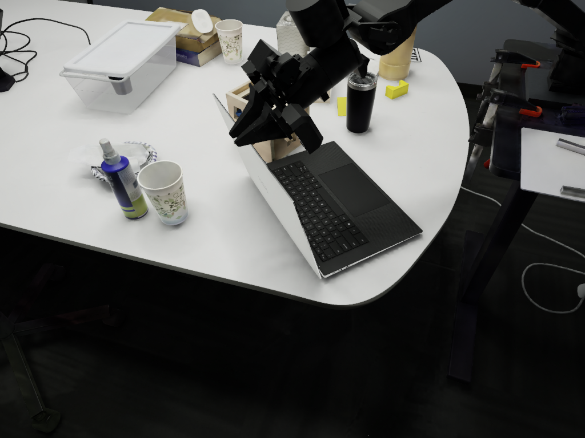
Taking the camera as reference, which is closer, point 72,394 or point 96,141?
point 96,141

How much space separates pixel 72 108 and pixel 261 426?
3.604 ft

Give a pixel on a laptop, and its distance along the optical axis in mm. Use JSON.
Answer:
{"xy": [352, 207], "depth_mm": 857}

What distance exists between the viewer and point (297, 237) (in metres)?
0.711

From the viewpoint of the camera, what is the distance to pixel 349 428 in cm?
122.0

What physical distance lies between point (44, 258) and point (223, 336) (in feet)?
2.868

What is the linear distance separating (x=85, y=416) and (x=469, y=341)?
1239mm

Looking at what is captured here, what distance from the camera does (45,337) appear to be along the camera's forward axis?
1.454 meters

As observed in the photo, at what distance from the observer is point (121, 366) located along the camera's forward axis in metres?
1.371

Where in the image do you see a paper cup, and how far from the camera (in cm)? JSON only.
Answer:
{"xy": [169, 183], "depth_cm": 86.0}

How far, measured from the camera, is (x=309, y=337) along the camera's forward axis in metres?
1.422

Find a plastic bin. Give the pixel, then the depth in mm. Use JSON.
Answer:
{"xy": [124, 89], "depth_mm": 1090}

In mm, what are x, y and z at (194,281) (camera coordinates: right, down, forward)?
(-384, 245, 1599)

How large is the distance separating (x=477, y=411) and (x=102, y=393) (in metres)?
1.178

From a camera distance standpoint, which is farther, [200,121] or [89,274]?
[89,274]

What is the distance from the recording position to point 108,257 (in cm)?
169.5

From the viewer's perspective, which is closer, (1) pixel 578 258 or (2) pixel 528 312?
(2) pixel 528 312

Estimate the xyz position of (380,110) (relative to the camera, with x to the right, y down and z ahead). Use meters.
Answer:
(0.245, -0.301, 1.131)

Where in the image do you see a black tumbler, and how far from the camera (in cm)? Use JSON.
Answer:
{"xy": [356, 94], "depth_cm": 97.3}

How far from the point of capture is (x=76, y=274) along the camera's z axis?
163.9 centimetres

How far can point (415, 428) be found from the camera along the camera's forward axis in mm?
1215
